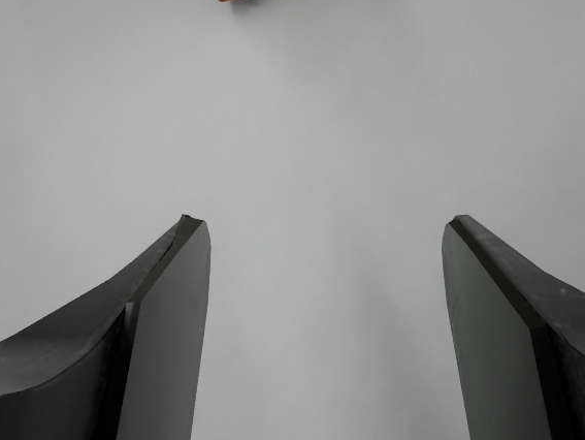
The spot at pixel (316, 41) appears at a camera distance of 11.4 inches.
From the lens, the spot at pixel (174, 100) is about 13.0 inches away.
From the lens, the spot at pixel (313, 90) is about 11.4 inches away.
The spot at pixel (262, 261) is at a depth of 11.8 inches.
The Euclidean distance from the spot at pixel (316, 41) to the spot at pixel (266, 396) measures 6.0 inches.
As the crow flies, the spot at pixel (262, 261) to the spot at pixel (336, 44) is 3.8 inches.
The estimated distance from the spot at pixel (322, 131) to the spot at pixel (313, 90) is 0.7 inches.
